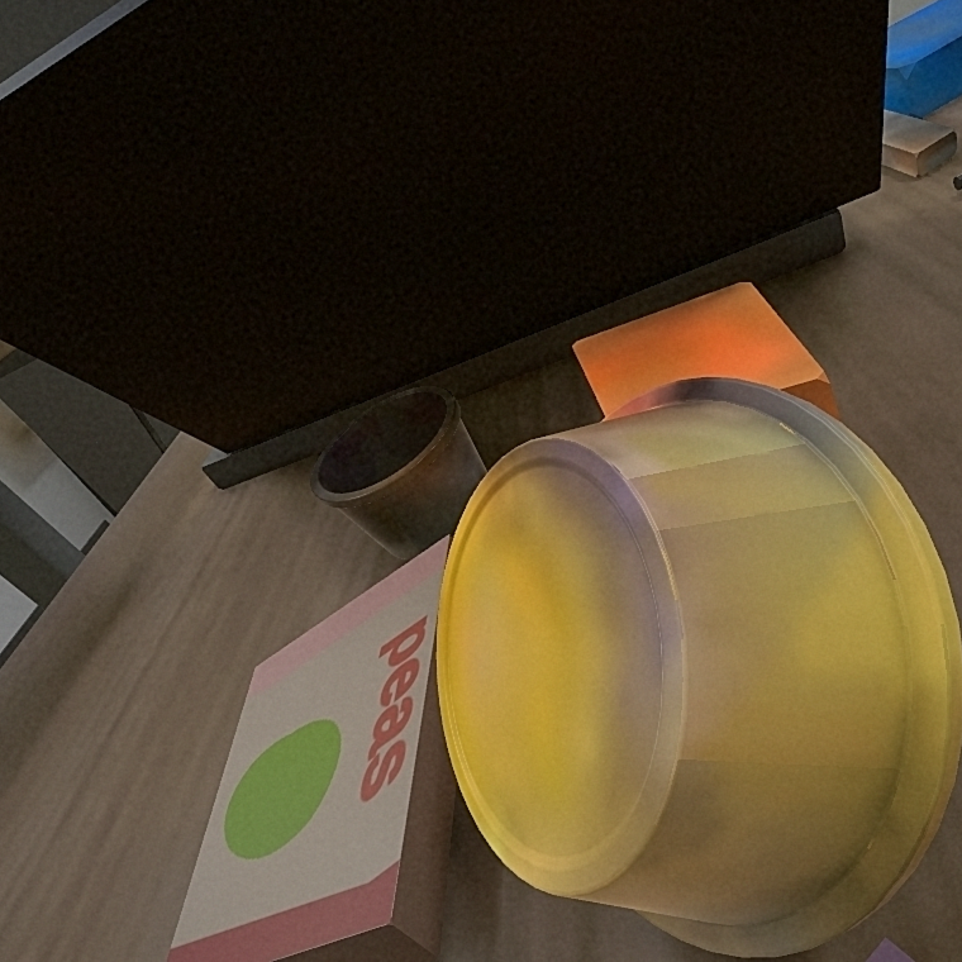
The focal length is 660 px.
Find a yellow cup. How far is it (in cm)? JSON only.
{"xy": [763, 661], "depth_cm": 7.8}
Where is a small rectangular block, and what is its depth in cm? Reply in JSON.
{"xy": [920, 146], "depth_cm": 30.0}
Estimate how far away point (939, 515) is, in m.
0.167
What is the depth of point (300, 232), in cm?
23.0
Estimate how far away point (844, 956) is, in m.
0.111
